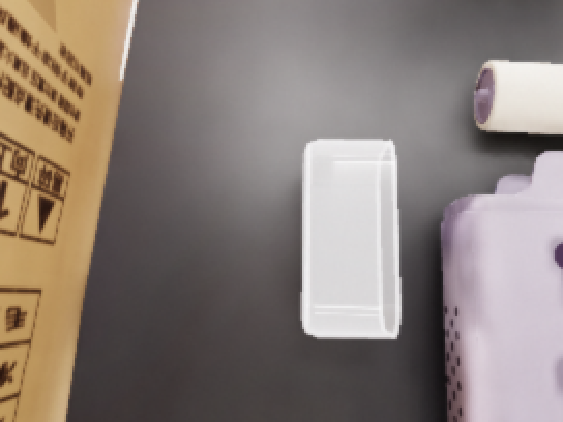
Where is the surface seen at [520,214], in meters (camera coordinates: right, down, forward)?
(0.086, 0.000, 0.180)

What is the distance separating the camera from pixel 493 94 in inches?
8.03

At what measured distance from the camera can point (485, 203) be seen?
18.3 centimetres

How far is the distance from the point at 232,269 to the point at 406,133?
3.88 inches

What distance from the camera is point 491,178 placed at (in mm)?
225

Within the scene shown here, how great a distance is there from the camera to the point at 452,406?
19.4 cm

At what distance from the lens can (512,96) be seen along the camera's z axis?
0.659 ft

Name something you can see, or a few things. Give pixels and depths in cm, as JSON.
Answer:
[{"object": "clear plastic container", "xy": [338, 183], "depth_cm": 18.4}, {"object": "cream lint roller", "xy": [504, 87], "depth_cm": 20.1}]

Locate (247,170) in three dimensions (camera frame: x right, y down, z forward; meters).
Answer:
(-0.015, -0.019, 0.230)

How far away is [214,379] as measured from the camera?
0.711ft

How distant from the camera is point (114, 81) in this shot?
0.233 m

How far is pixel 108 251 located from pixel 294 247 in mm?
80

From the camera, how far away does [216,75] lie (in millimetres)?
238
